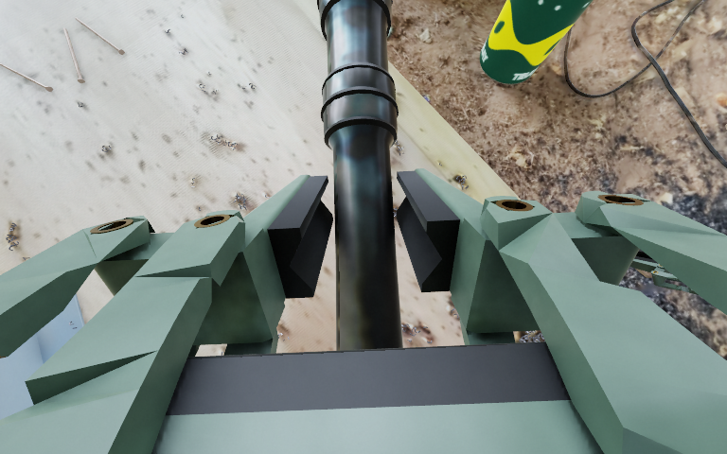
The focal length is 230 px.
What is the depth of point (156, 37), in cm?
19.9
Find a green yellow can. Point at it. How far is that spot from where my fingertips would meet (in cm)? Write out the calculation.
Where the fingertips would meet: pixel (363, 197), depth ≈ 10.0 cm
Green yellow can: pixel (517, 57), depth ≈ 59.0 cm
Forward = object depth − fingertip depth = 59.0 − 10.0 = 49.0 cm
Right of the fingertips ≈ 40.1 cm
Down from the fingertips ≈ -43.0 cm
Total distance = √(forward² + right² + down²) = √(49.0² + 40.1² + (-43.0)²) = 76.5 cm
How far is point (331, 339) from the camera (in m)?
0.146
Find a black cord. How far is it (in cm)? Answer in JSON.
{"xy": [639, 43], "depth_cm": 64.8}
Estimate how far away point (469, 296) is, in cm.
4.9
